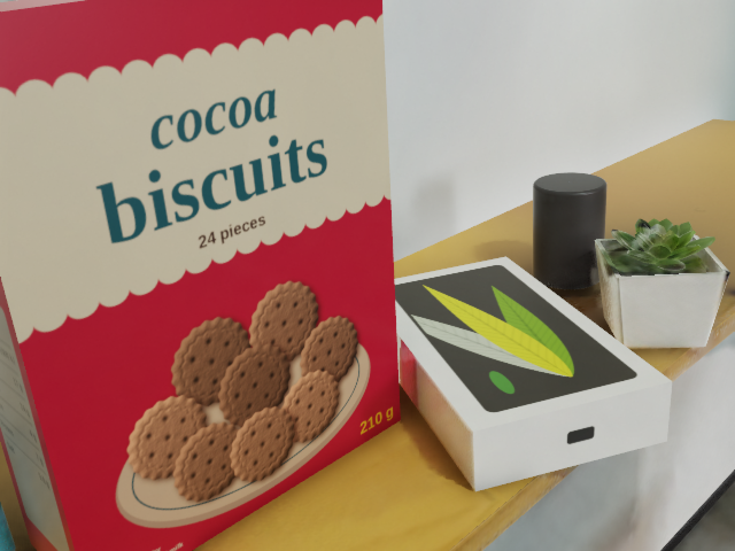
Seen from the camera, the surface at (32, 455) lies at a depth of 25 cm.
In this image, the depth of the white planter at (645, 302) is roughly 38 cm.
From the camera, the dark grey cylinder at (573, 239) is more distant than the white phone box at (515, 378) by 13 cm.
